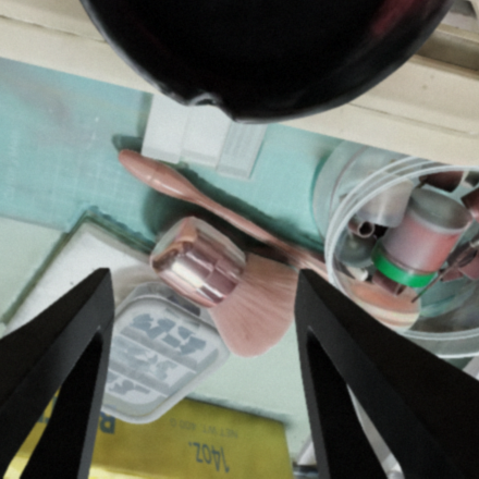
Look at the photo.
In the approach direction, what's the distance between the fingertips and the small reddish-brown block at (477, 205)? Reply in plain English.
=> 85 millimeters.
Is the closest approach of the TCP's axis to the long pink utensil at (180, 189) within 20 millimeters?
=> no
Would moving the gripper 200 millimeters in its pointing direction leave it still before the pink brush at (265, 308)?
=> no
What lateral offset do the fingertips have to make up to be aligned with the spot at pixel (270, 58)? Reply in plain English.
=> From here, 17 millimeters right.
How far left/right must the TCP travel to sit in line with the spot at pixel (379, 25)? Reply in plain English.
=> For the spot at pixel (379, 25): 42 millimeters right.
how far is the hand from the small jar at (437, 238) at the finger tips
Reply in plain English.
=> Roughly 128 millimeters.
